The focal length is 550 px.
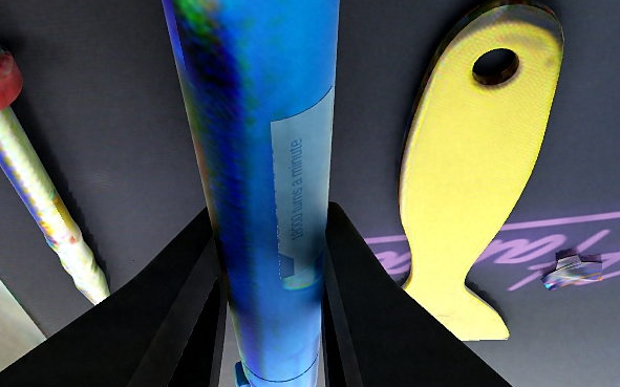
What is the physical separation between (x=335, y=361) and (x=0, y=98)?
73 millimetres

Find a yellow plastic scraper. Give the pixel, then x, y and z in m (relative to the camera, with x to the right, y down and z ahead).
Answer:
(456, 202), at (0.035, 0.002, 0.131)

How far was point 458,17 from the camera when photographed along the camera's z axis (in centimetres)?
9.8

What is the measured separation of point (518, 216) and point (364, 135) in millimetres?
52

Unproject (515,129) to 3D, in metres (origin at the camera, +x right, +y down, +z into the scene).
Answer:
(0.042, -0.013, 0.113)

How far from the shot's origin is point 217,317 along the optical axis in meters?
0.097

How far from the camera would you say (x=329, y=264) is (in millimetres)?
83

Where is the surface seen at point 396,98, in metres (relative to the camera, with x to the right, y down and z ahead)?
(0.018, -0.019, 0.112)

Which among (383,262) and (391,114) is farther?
(383,262)

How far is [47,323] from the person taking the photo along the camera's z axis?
0.607 ft

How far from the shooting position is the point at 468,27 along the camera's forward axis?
9.5 cm

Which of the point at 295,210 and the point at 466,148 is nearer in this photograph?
the point at 295,210

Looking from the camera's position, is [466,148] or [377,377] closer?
[377,377]

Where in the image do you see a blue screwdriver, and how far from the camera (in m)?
[249, 6], 0.051 m

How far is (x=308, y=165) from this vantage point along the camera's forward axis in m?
0.071

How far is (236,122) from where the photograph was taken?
0.062 m

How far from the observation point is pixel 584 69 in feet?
0.353

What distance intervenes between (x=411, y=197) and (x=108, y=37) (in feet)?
0.243

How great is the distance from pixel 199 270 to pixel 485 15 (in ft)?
0.206
